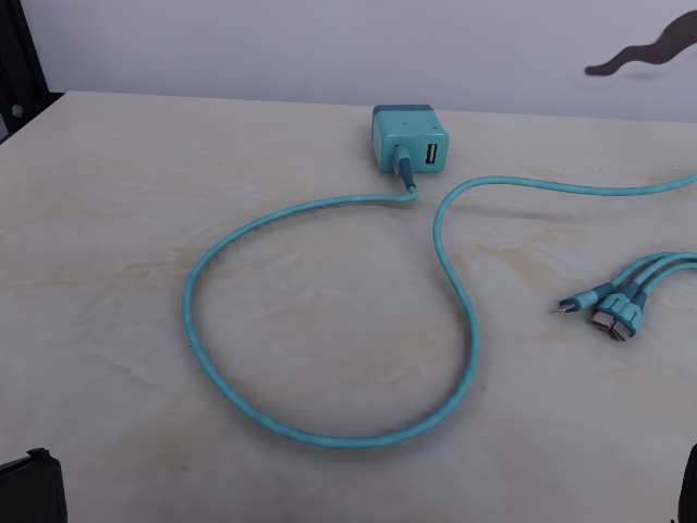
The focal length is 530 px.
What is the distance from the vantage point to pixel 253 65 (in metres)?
0.440

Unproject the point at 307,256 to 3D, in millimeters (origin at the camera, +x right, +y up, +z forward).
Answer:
(-20, 2, 256)

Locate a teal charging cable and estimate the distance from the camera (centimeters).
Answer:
(331, 442), 17.1 centimeters

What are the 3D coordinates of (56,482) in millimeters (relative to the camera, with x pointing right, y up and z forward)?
(-42, -32, 76)

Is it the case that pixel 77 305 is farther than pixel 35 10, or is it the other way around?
pixel 35 10

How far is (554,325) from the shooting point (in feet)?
0.736

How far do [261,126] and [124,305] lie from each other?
0.186 m

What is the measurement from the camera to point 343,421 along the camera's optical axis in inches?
7.24

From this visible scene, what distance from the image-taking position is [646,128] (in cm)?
38.9

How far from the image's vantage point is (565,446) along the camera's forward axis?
17.9 cm

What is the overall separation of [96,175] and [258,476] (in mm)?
220

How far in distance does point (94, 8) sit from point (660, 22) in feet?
1.448

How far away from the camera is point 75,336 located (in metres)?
0.211

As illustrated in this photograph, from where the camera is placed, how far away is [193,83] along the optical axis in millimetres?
450

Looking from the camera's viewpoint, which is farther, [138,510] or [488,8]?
[488,8]

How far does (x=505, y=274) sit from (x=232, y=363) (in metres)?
0.132

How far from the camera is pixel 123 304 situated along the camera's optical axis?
226 millimetres

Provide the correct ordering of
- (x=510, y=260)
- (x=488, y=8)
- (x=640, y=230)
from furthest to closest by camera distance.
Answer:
(x=488, y=8) > (x=640, y=230) > (x=510, y=260)
